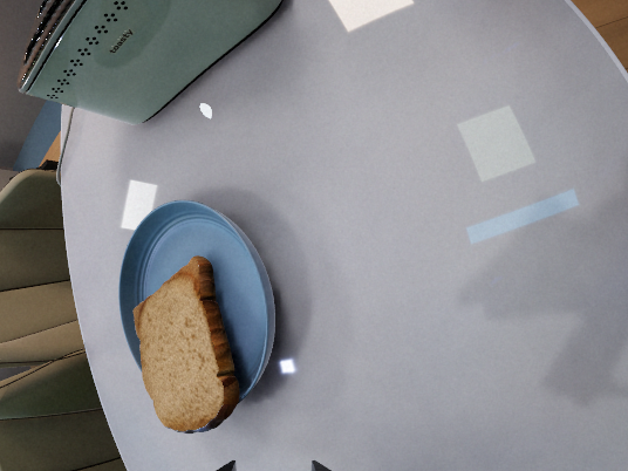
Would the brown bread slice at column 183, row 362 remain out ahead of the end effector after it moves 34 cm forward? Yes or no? no
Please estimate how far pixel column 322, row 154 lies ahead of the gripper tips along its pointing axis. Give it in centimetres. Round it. Estimated 13 cm.
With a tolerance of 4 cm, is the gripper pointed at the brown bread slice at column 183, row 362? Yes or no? no
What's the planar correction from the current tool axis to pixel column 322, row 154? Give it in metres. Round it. Go 0.04 m to the right and 0.17 m up.
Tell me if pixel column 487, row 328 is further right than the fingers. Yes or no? yes
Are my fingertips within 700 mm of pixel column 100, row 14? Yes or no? yes
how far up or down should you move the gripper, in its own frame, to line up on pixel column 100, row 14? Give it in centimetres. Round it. The up/down offset of pixel column 100, row 14 from the tool axis, in the tool frame, is 30 cm up.
